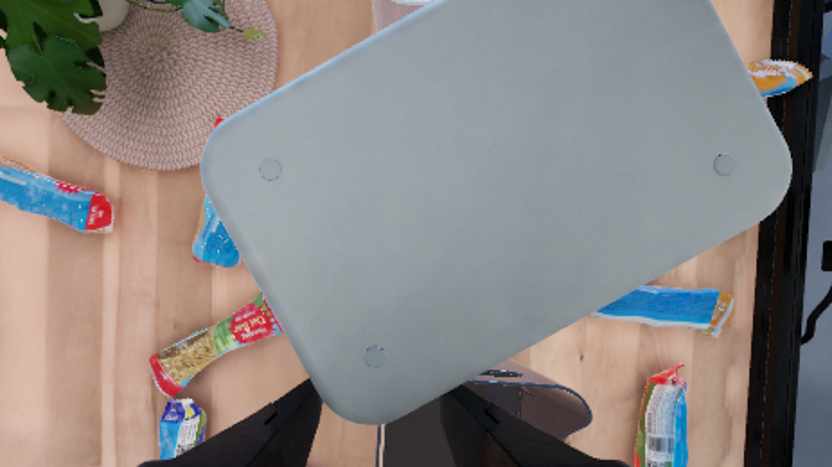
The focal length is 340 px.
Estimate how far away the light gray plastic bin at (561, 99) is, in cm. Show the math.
Real span ≈ 17.6 cm
Opposite edges: (260, 292), (729, 37)
Span in pixels = √((729 − 260)² + (292 − 37)²) = 534 px
Depth = focal length × real span / span in pixels = 340 × 17.6 / 534 = 11.2 cm
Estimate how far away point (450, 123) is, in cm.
11.3
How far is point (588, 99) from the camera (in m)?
0.112
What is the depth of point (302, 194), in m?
0.114
